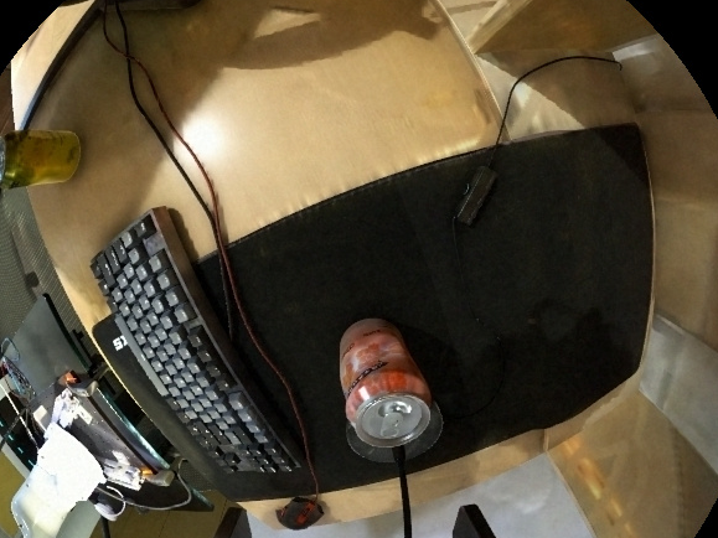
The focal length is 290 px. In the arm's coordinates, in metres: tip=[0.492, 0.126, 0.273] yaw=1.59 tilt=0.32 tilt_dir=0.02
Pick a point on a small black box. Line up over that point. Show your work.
Small black box: pixel (473, 203)
Going straight down, the gripper lands at: (349, 319)
Gap right in the image: about 0.109 m
Gap up in the image: about 0.121 m
Image right, in the arm's axes = (cos(yaw), sin(yaw)) = (cos(1.59), sin(1.59)) = (-0.019, 1.000)
Image up, in the arm's axes = (-sin(yaw), cos(yaw)) = (-1.000, -0.019)
Move = gap right * image right + gap up * image up = 0.109 * (-0.019, 1.000) + 0.121 * (-1.000, -0.019) = (-0.123, 0.107) m
New position = tip + move = (0.492, 0.126) + (-0.123, 0.107) = (0.369, 0.233) m
Length of the move = sqrt((-0.123)^2 + 0.107^2) = 0.163 m
Lined up before moving (within 0.02 m)? 0.163 >= 0.02, so no
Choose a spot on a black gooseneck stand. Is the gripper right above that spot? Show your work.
Black gooseneck stand: pixel (423, 439)
Going straight down, the gripper lands at: (349, 319)
Gap right in the image: about 0.096 m
Gap up in the image: about -0.157 m
Image right, in the arm's axes = (cos(yaw), sin(yaw)) = (cos(1.59), sin(1.59)) = (-0.019, 1.000)
Image up, in the arm's axes = (-sin(yaw), cos(yaw)) = (-1.000, -0.019)
Move = gap right * image right + gap up * image up = 0.096 * (-0.019, 1.000) + (-0.157) * (-1.000, -0.019) = (0.155, 0.099) m
New position = tip + move = (0.492, 0.126) + (0.155, 0.099) = (0.647, 0.225) m
Length of the move = sqrt(0.155^2 + 0.099^2) = 0.184 m
Lined up (within 0.02 m)? 0.184 >= 0.02, so no
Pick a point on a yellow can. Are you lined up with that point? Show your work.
Yellow can: pixel (52, 167)
Going straight down, the gripper lands at: (349, 319)
Gap right in the image: about -0.333 m
Gap up in the image: about 0.201 m
Image right, in the arm's axes = (cos(yaw), sin(yaw)) = (cos(1.59), sin(1.59)) = (-0.019, 1.000)
Image up, in the arm's axes = (-sin(yaw), cos(yaw)) = (-1.000, -0.019)
Move = gap right * image right + gap up * image up = -0.333 * (-0.019, 1.000) + 0.201 * (-1.000, -0.019) = (-0.195, -0.337) m
New position = tip + move = (0.492, 0.126) + (-0.195, -0.337) = (0.297, -0.211) m
Length of the move = sqrt((-0.195)^2 + (-0.337)^2) = 0.389 m
Lined up (within 0.02 m)? 0.389 >= 0.02, so no
